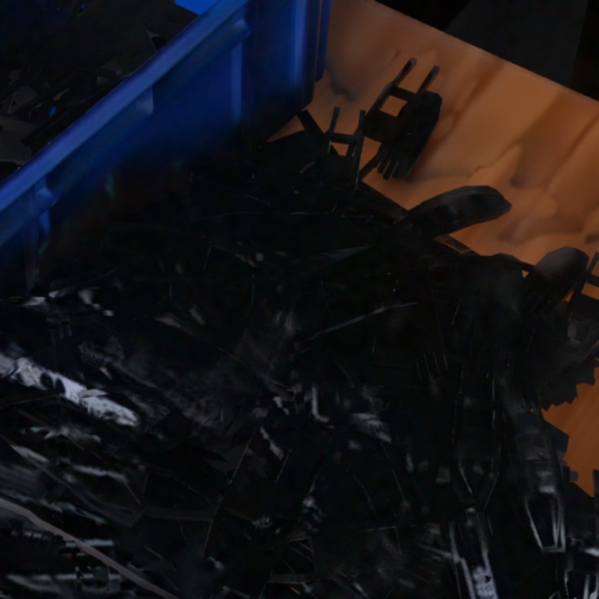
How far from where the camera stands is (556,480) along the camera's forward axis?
2.562 ft

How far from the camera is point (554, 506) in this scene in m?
0.785

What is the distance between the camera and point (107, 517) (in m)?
0.728

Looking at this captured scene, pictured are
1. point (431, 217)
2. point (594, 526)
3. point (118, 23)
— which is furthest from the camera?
point (118, 23)

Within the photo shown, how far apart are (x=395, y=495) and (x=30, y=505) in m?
0.160

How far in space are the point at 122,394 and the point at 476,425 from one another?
0.544ft

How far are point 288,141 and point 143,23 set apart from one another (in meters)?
0.106

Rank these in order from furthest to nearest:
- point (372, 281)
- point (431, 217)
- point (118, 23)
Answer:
point (118, 23) → point (431, 217) → point (372, 281)

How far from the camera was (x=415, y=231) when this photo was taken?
0.895 meters

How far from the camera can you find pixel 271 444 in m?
0.759

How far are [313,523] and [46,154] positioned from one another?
0.669 feet

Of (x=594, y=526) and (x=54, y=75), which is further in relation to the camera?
(x=54, y=75)

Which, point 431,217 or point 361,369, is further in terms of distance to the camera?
point 431,217

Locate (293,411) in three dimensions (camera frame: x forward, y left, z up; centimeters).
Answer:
(77.3, 0.3, -5.0)

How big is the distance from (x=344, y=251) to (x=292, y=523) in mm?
173

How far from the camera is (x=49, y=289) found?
0.816 meters

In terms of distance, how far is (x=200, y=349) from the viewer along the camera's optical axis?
2.569 feet

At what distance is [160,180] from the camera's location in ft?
2.899

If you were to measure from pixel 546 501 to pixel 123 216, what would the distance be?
0.825 feet

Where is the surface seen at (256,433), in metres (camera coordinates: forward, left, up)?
(0.758, 0.019, -0.059)

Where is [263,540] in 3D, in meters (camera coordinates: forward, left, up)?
(0.732, 0.015, -0.103)

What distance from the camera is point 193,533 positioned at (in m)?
0.735

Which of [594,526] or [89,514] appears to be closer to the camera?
[89,514]
